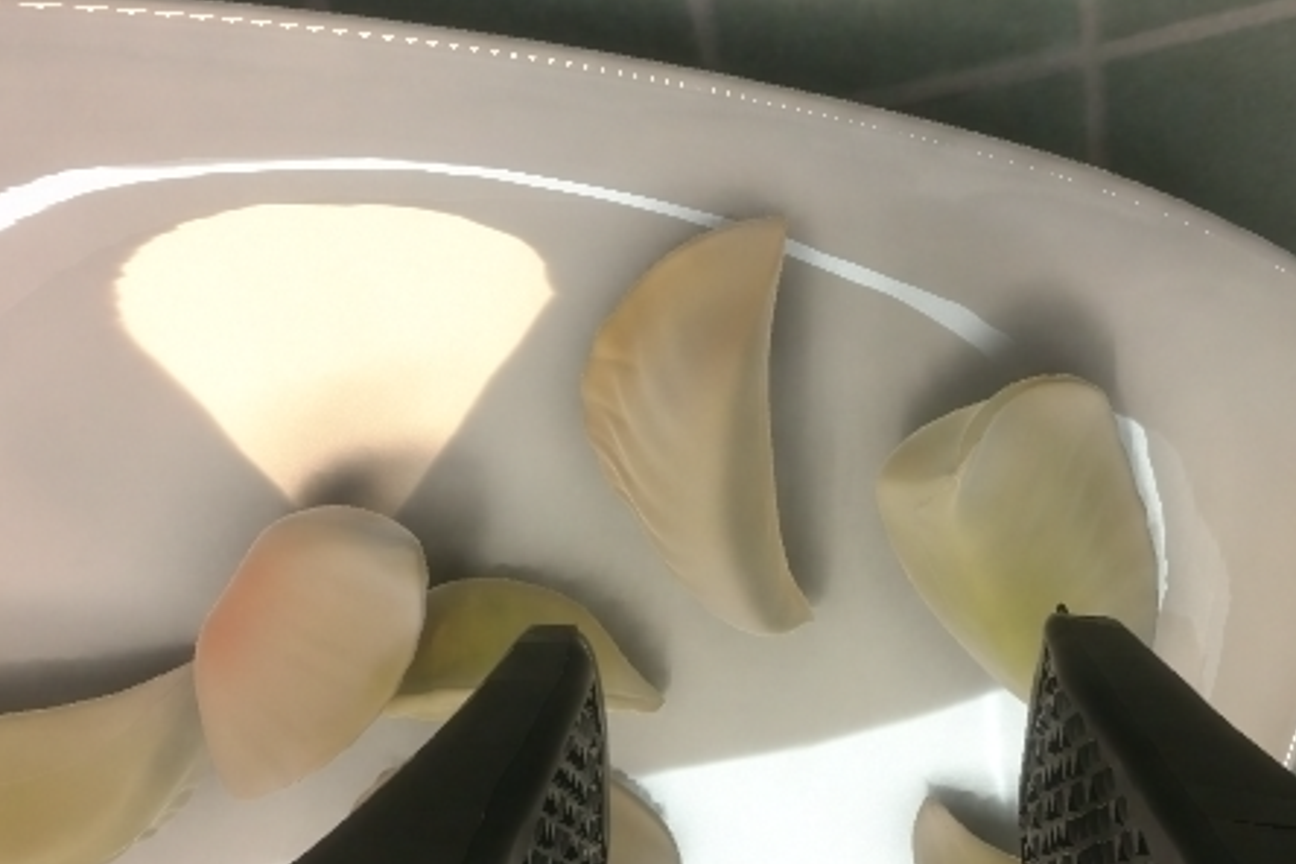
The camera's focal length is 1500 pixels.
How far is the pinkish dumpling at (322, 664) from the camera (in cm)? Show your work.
Actual size ≈ 2.7 cm
Opposite edges: (219, 599), (384, 704)
Size in the image = √((384 - 219)² + (704 - 599)²) = 196 px
Depth = focal length · actual size / size in the image = 1500 · 2.7 / 196 = 20.7 cm
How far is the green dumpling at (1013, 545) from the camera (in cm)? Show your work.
Actual size ≈ 3.3 cm
Opposite edges: (916, 587), (1138, 493)
Size in the image = √((1138 - 916)² + (587 - 493)²) = 241 px
Depth = focal length · actual size / size in the image = 1500 · 3.3 / 241 = 20.5 cm
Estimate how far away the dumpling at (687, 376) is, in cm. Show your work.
Actual size ≈ 4.7 cm
Opposite edges: (678, 248), (705, 606)
Size in the image = √((705 - 678)² + (606 - 248)²) = 359 px
Depth = focal length · actual size / size in the image = 1500 · 4.7 / 359 = 19.6 cm
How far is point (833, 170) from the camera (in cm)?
18.7
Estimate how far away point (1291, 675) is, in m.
0.214
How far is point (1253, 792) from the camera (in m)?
0.088
